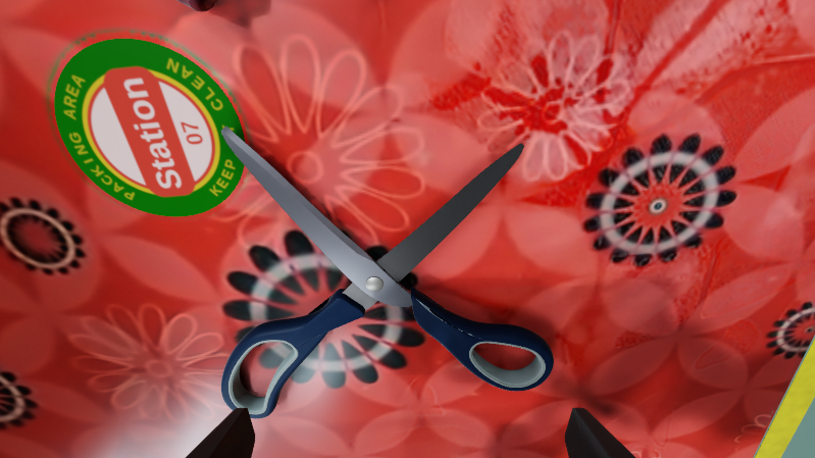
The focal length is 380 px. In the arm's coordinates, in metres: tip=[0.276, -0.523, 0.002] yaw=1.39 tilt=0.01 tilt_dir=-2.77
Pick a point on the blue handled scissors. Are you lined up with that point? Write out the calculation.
Blue handled scissors: at (462, 339)
Spot straight below the gripper: (410, 266)
Gap right in the image ≈ 0.026 m
Gap up in the image ≈ -0.040 m
Image right, in the arm's axes = (cos(yaw), sin(yaw)) = (cos(1.39), sin(1.39)) = (0.180, 0.984)
Image up, in the arm's axes = (-sin(yaw), cos(yaw)) = (-0.984, 0.180)
Move = gap right × image right + gap up × image up = 0.026 × (0.180, 0.984) + (-0.040) × (-0.984, 0.180) = (0.044, 0.018) m
Target = tip + move = (0.276, -0.523) + (0.044, 0.018) = (0.320, -0.505) m
Length of the move = √(0.044² + 0.018²) = 0.048 m
Lined up (within 0.02 m)? 0.048 ≥ 0.02, so no
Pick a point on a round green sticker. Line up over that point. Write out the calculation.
Round green sticker: at (164, 166)
Spot straight below the gripper: (410, 266)
Gap right in the image ≈ -0.105 m
Gap up in the image ≈ 0.048 m
Image right, in the arm's axes = (cos(yaw), sin(yaw)) = (cos(1.39), sin(1.39)) = (0.180, 0.984)
Image up, in the arm's axes = (-sin(yaw), cos(yaw)) = (-0.984, 0.180)
Move = gap right × image right + gap up × image up = -0.105 × (0.180, 0.984) + 0.048 × (-0.984, 0.180) = (-0.066, -0.095) m
Target = tip + move = (0.276, -0.523) + (-0.066, -0.095) = (0.210, -0.618) m
Length of the move = √((-0.066)² + (-0.095)²) = 0.116 m
Lined up before the move (within 0.02 m)? 0.116 ≥ 0.02, so no
